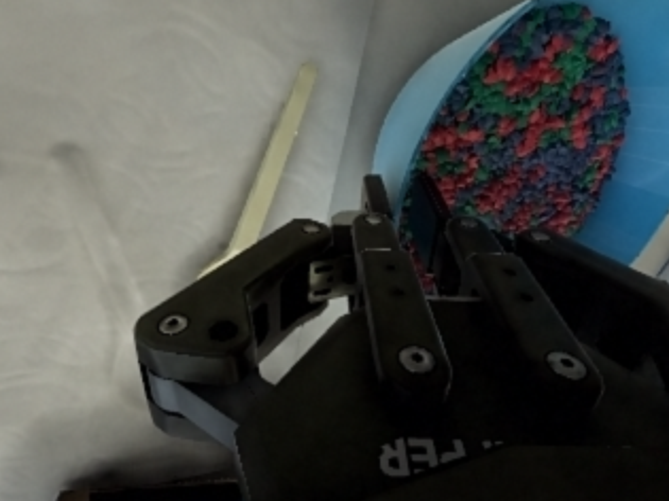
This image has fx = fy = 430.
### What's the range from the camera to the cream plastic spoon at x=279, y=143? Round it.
18 centimetres

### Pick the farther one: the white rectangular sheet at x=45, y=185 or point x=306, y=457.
the white rectangular sheet at x=45, y=185

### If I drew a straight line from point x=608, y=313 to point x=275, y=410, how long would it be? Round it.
8 centimetres

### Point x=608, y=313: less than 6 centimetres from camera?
no

